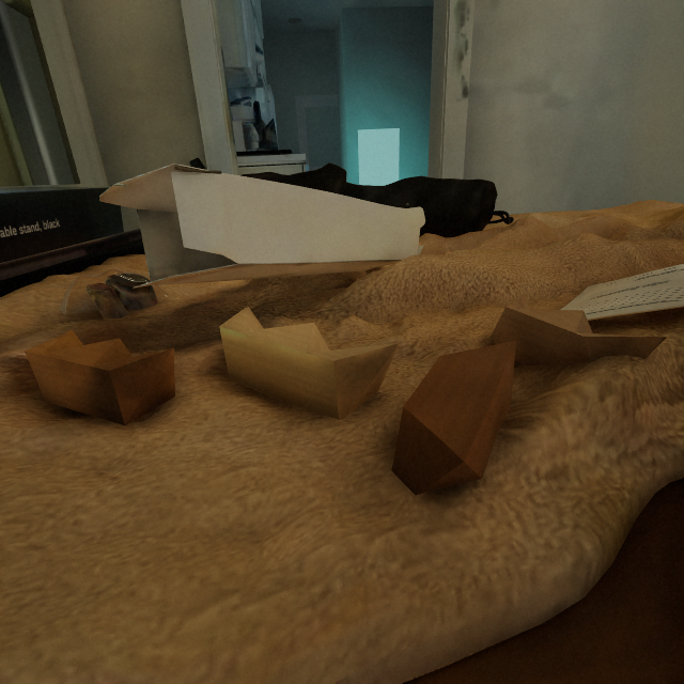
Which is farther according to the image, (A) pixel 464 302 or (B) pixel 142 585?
(A) pixel 464 302

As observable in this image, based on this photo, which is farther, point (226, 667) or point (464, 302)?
point (464, 302)

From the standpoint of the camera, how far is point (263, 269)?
0.647 feet

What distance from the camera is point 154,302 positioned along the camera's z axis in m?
0.262

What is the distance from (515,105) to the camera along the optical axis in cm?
154.6

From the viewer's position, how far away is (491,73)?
1.496 m

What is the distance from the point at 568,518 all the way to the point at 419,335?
0.102 metres

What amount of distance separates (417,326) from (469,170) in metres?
1.659

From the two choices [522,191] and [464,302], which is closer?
[464,302]

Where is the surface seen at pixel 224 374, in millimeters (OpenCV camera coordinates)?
(-49, 14, 169)

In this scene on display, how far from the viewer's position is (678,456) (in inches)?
4.31

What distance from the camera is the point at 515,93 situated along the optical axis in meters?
1.531

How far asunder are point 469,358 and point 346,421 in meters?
0.044

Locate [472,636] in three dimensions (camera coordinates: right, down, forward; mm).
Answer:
(24, 53, 73)

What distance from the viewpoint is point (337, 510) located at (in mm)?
96

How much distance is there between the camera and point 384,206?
0.248 metres

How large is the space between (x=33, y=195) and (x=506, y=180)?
1651 mm
